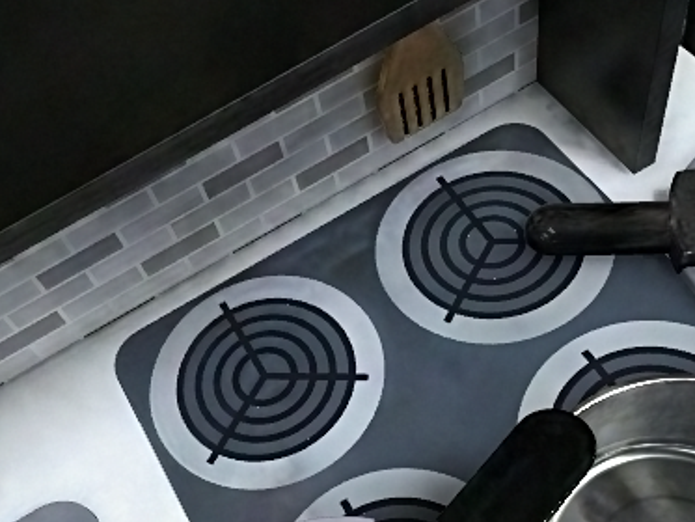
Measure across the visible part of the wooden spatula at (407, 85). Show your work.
Physical size ≈ 4.8 cm
Opposite edges: (376, 104), (461, 55)
Apparent size = sqrt((461 - 376)^2 + (104 - 55)^2) = 98 px
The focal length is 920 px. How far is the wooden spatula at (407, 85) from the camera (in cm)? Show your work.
Distance from the camera = focal length * physical size / apparent size = 920 * 4.8 / 98 = 45.1 cm
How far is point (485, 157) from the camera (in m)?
0.489
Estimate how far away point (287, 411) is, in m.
0.441
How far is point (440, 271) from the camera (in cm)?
46.1
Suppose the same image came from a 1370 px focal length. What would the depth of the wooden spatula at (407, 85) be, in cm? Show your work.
Distance from the camera = focal length * physical size / apparent size = 1370 * 4.8 / 98 = 67.1 cm
